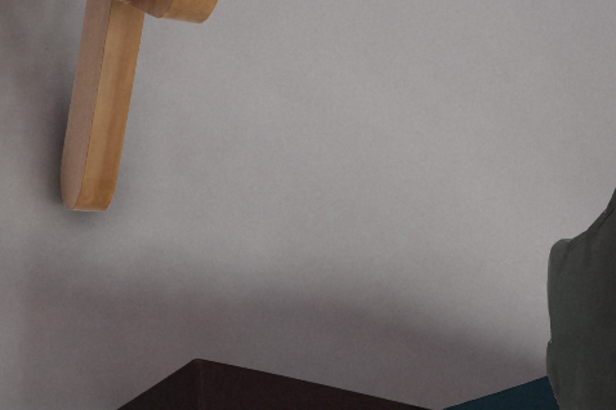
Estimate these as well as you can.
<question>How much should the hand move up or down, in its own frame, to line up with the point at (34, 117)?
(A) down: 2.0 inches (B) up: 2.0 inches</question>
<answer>A</answer>
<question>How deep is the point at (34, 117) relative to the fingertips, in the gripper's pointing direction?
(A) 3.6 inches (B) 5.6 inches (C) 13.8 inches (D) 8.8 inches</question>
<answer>D</answer>
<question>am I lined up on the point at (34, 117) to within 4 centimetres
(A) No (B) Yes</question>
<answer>A</answer>
